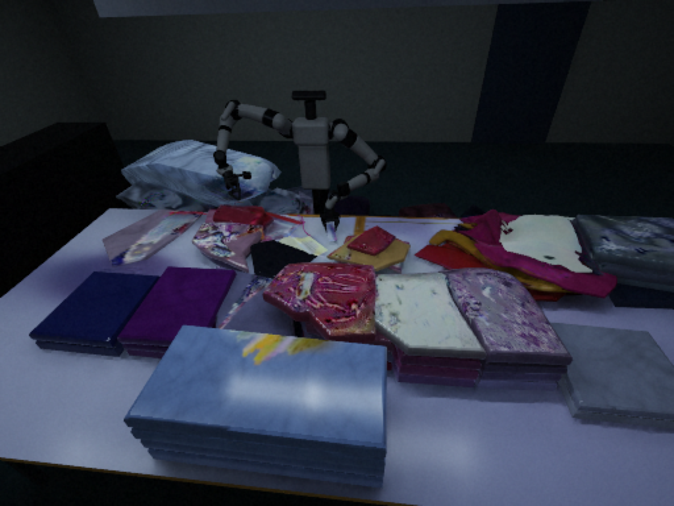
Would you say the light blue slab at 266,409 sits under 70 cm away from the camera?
Nope

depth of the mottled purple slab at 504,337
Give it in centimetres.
Around 111.9 cm

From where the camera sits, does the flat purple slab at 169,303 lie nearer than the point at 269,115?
Yep

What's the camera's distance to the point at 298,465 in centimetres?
Around 94.2 cm

